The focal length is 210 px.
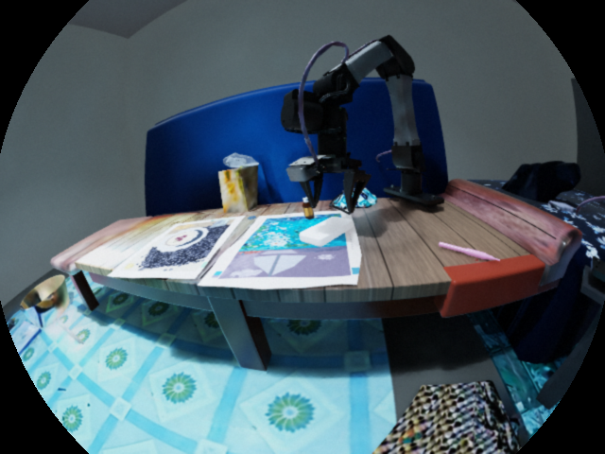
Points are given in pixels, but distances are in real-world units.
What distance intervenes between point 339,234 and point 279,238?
12.3cm

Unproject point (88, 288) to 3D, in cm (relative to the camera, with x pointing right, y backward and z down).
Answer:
(-95.1, -58.2, 27.5)

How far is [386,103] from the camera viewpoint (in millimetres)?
652

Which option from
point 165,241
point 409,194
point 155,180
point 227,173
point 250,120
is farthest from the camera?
point 155,180

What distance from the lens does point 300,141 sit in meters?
0.72

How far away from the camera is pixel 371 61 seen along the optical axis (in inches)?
14.38

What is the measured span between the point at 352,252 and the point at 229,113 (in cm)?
74.7

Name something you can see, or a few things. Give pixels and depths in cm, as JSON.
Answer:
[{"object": "pink pen", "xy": [473, 253], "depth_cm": 27.4}, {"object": "white power bank", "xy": [319, 238], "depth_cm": 38.0}, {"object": "clear plastic bag", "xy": [250, 162], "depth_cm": 65.7}, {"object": "black bag", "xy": [535, 176], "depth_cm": 41.2}, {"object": "cardboard box", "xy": [236, 180], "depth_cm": 64.4}]

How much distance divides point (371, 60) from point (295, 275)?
1.571ft

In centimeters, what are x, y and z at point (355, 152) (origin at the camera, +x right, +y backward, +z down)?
(18.4, -69.2, -25.5)

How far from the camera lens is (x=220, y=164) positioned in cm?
77.9

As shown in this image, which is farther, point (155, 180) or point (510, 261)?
point (155, 180)

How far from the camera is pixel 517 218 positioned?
0.31 meters

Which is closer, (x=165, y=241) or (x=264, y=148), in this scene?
(x=165, y=241)

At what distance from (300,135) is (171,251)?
559 mm

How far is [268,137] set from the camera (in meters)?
0.74

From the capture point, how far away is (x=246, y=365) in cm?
42.4

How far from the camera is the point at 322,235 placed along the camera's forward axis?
38.8cm
